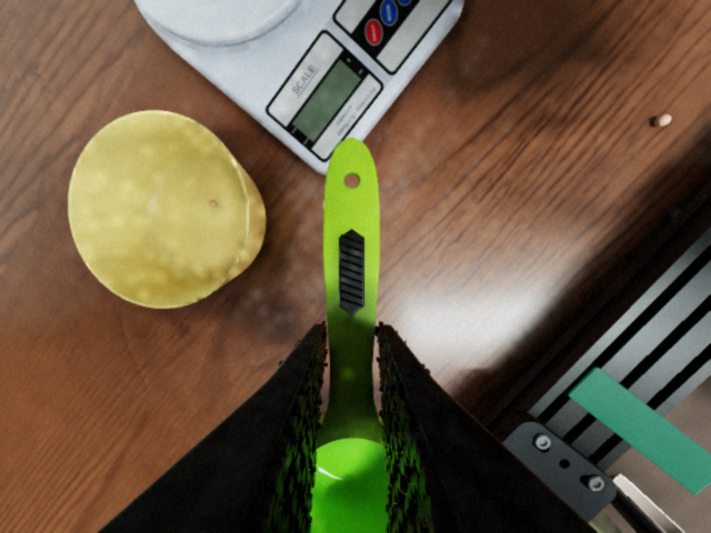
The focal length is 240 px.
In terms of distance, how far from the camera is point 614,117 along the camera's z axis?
16.5 cm

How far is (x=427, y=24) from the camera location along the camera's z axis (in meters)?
0.155

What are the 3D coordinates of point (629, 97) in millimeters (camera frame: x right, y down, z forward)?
(186, -115, 163)

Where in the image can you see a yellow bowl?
(177, 173)

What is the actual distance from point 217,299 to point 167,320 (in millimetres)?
50

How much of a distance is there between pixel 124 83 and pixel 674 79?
40.1 centimetres

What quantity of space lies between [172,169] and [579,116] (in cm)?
30.0

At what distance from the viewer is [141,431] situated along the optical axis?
21.7cm

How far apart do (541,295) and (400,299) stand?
0.103 meters

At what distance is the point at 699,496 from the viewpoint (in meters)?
0.885

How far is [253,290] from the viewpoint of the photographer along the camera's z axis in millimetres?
197

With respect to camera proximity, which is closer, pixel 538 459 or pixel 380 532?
pixel 380 532

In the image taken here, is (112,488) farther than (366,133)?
Yes

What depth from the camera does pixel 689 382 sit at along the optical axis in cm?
14.2

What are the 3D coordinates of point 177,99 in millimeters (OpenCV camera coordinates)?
(-142, -133, 191)

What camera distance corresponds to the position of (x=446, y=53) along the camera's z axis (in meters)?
0.171

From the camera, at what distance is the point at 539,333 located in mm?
180

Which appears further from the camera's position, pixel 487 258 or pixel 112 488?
pixel 112 488
